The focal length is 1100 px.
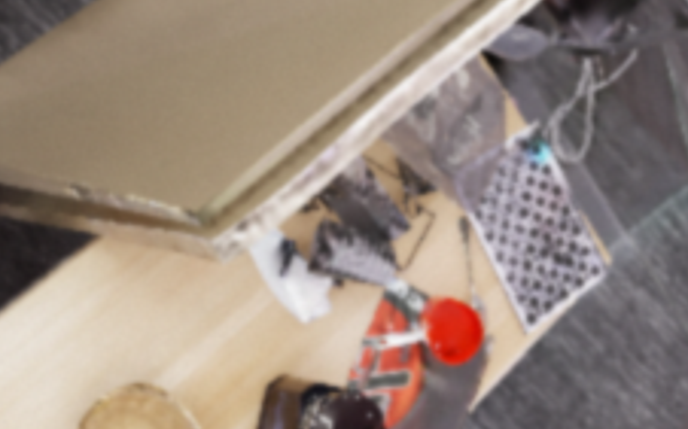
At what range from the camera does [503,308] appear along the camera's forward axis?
186.9 centimetres

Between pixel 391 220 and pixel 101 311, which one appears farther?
pixel 391 220

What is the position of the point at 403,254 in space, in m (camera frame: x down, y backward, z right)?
(0.063, -1.780, 0.095)

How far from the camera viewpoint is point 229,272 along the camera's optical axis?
1.630 metres

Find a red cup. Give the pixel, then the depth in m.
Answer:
(439,330), 1.779 m

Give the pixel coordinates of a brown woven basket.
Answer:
[132, 406]

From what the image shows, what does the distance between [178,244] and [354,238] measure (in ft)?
1.372

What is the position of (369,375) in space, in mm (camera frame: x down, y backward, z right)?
(247, -1715, 39)

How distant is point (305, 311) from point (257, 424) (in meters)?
0.181

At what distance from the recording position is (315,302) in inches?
66.41

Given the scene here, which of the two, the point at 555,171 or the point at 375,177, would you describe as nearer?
the point at 375,177

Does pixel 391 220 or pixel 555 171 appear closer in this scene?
pixel 391 220

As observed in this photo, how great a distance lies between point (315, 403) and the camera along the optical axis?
1.535 metres

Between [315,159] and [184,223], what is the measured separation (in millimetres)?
175

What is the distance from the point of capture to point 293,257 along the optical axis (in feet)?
5.478

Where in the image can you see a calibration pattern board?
[564, 257]

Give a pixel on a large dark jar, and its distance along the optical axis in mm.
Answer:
[318, 415], 1501 mm

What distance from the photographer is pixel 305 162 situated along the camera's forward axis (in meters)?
1.281

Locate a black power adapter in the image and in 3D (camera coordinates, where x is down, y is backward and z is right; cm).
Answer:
[351, 247], at (5.0, -165.9, 1.1)

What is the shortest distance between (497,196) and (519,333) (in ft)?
0.761

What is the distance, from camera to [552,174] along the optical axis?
6.338 ft

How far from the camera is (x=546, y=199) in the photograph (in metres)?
1.921
